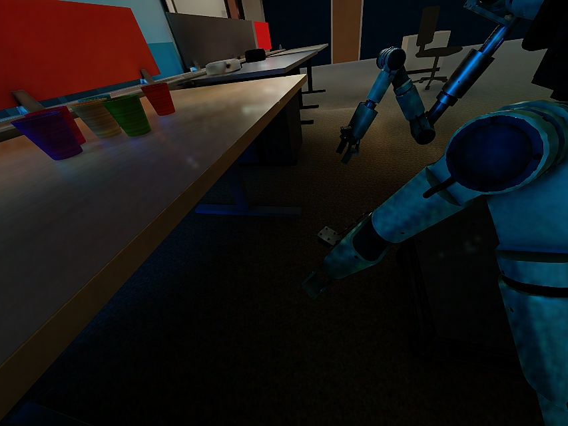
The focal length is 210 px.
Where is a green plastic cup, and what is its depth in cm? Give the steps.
Pixel: (120, 106)
Opposite edges: (119, 96), (134, 137)
Apparent size = sqrt((134 - 119)^2 + (137 - 96)^2) = 44 px
Physical size ≈ 10.6 cm
Distance from the camera = focal length * physical size / apparent size = 210 * 10.6 / 44 = 50.6 cm
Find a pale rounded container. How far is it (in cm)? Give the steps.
Pixel: (223, 68)
Opposite edges: (205, 70), (240, 64)
Apparent size = sqrt((240 - 205)^2 + (70 - 64)^2) = 36 px
Physical size ≈ 25.9 cm
Distance from the camera = focal length * physical size / apparent size = 210 * 25.9 / 36 = 151.1 cm
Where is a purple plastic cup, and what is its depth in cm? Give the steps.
Pixel: (47, 126)
Opposite edges: (38, 146), (63, 117)
Apparent size = sqrt((63 - 38)^2 + (146 - 117)^2) = 38 px
Physical size ≈ 7.7 cm
Distance from the camera = focal length * physical size / apparent size = 210 * 7.7 / 38 = 42.6 cm
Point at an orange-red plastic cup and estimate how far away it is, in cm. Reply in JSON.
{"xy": [162, 103], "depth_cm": 65.9}
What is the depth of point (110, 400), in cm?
72.4
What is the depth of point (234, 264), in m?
1.113
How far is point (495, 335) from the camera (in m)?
0.416
